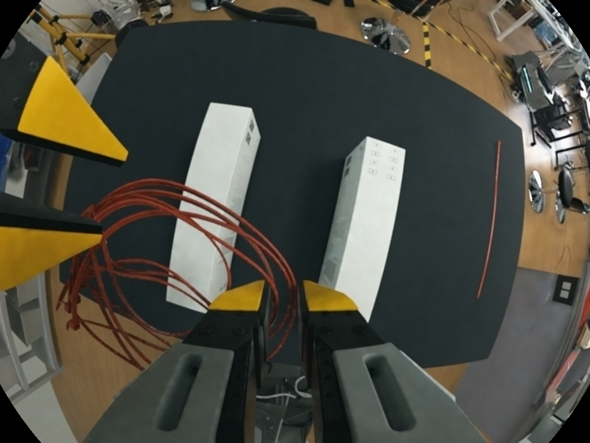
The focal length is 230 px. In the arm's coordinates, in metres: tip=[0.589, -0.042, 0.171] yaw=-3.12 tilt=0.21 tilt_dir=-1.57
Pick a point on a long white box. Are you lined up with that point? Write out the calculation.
Long white box: at (356, 213)
Spot straight below the gripper: (282, 243)
Gap right in the picture ≈ 0.093 m
Gap up in the picture ≈ 0.048 m
Picture right, in the arm's axes = (cos(yaw), sin(yaw)) = (cos(-3.12), sin(-3.12)) = (-1.000, -0.022)
Picture up, in the arm's axes = (-sin(yaw), cos(yaw)) = (0.022, -1.000)
Move = gap right × picture right + gap up × picture up = 0.093 × (-1.000, -0.022) + 0.048 × (0.022, -1.000) = (-0.092, -0.050) m
Goal = tip + move = (0.589, -0.042) + (-0.092, -0.050) = (0.497, -0.092) m
Length of the move = √((-0.092)² + (-0.050)²) = 0.105 m
Lined up (within 0.02 m)? 0.105 ≥ 0.02, so no
